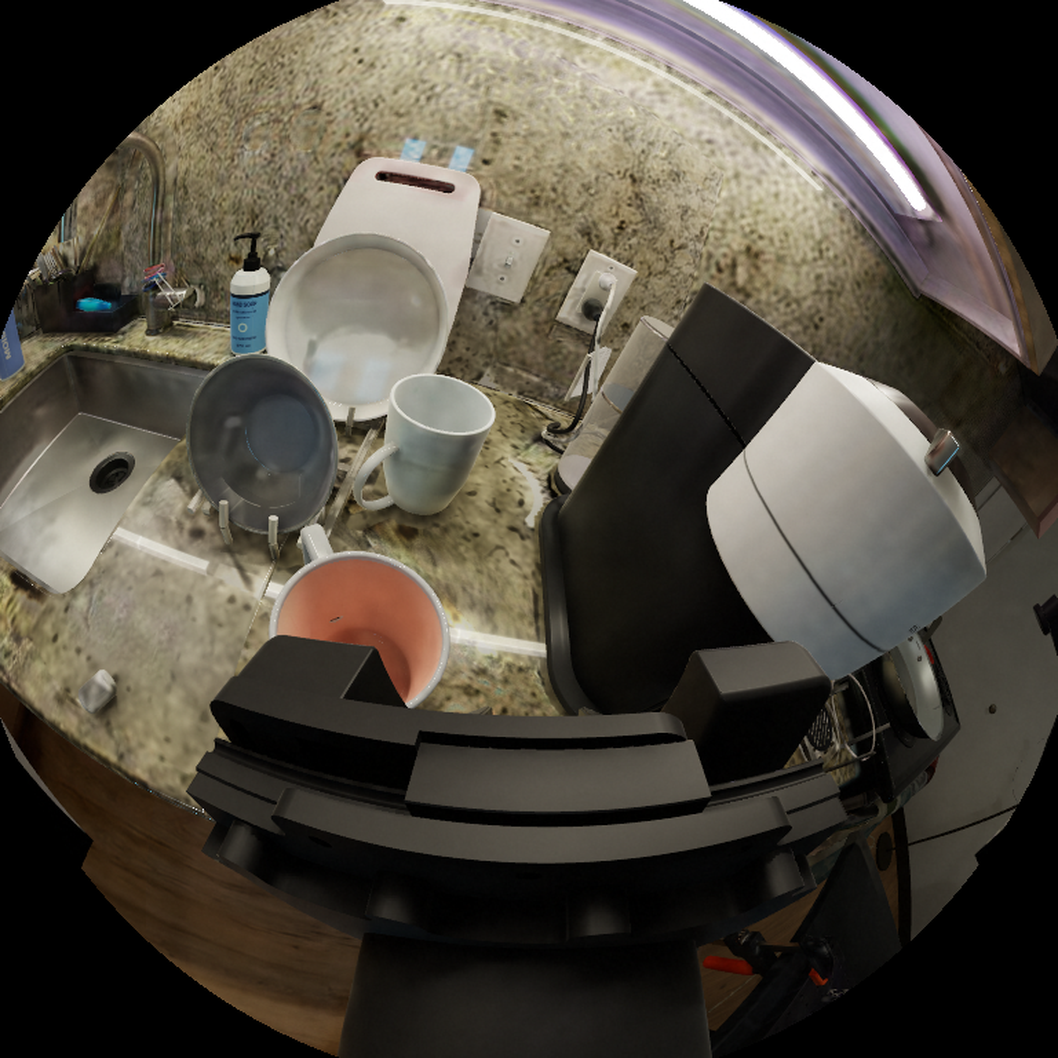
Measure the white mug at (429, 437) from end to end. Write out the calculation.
Actual size ≈ 13.3 cm
Edges: (401, 508), (453, 378)
Size in the image = sqrt((453 - 401)^2 + (508 - 378)^2) = 140 px
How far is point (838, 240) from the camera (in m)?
0.339
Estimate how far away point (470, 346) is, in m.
0.531
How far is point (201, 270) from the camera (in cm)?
36.5
